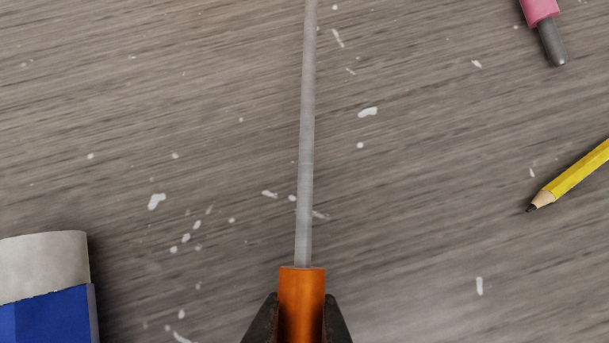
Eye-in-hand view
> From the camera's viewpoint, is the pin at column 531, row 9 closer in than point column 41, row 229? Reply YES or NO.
NO
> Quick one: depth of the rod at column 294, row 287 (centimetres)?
8.4
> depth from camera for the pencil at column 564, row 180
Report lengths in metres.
0.146
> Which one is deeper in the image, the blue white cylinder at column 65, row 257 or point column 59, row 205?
point column 59, row 205
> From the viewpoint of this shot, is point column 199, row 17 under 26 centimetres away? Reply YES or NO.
YES
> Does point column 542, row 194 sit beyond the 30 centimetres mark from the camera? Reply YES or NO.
NO
